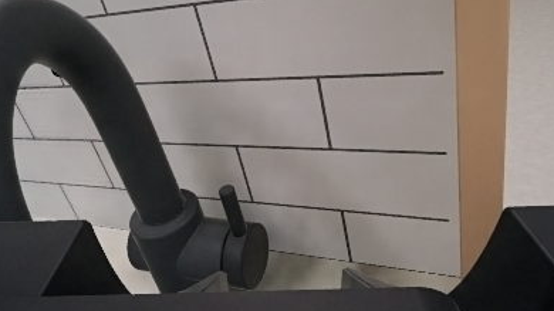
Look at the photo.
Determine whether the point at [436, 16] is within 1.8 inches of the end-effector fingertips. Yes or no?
No.
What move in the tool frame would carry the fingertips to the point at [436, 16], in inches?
2.1 inches right / 3.3 inches up / 1.7 inches forward.
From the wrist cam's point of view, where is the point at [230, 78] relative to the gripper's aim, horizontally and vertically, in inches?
0.9 inches left / 1.7 inches up.
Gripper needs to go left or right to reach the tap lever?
Left.
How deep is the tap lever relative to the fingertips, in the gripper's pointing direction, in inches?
About 1.8 inches.
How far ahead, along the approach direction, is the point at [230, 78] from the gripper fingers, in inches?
About 3.0 inches.
